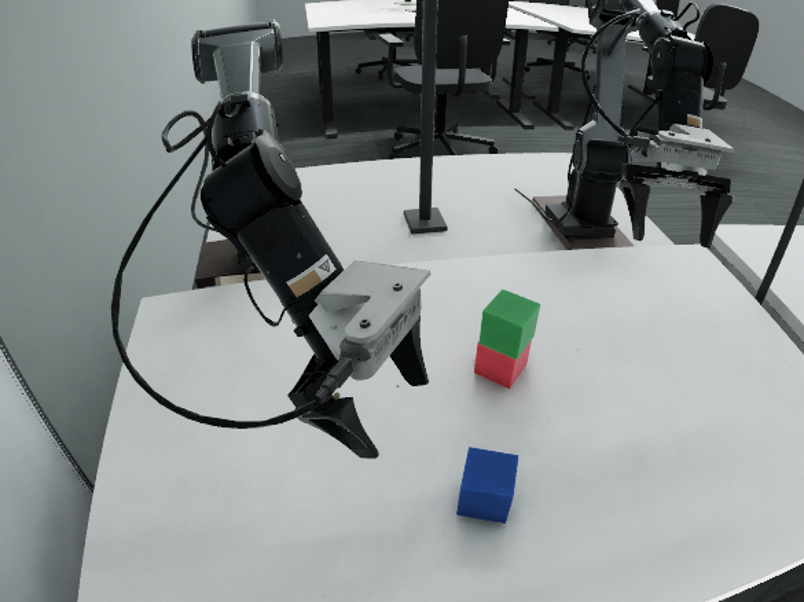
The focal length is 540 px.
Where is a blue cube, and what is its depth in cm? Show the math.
Position in the image: (485, 480)
Edges: (482, 519), (494, 450)
Span in the image = sqrt((494 - 482)**2 + (519 - 450)**2) = 70 px
True span ~ 6.9 cm
Depth = focal length * true span / span in the image = 540 * 6.9 / 70 = 53.2 cm
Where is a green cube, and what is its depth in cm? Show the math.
Position in the image: (509, 337)
Edges: (497, 351), (519, 295)
Span in the image = sqrt((519 - 497)**2 + (351 - 295)**2) = 60 px
True span ~ 7.0 cm
Depth = focal length * true span / span in the image = 540 * 7.0 / 60 = 63.0 cm
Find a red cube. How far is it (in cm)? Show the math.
Position in the image: (502, 369)
Edges: (475, 359), (526, 365)
Span in the image = sqrt((526 - 475)**2 + (365 - 359)**2) = 51 px
True span ~ 6.5 cm
Depth = focal length * true span / span in the image = 540 * 6.5 / 51 = 68.8 cm
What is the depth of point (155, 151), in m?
1.591
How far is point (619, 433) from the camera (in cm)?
60.2
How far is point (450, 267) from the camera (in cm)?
83.2
